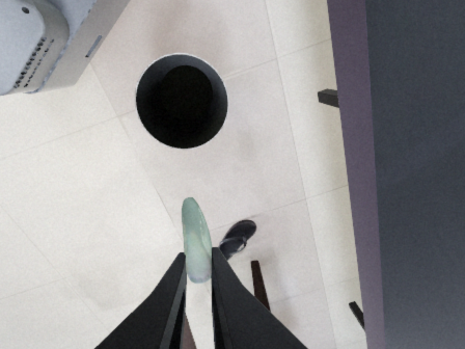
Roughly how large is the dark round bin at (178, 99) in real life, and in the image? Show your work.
Physical size: about 24.6 cm
Opposite edges: (181, 53), (181, 149)
Size in the image = 149 - 53 = 96 px
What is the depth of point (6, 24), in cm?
44.4
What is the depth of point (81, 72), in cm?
75.1
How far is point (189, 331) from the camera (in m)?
1.021
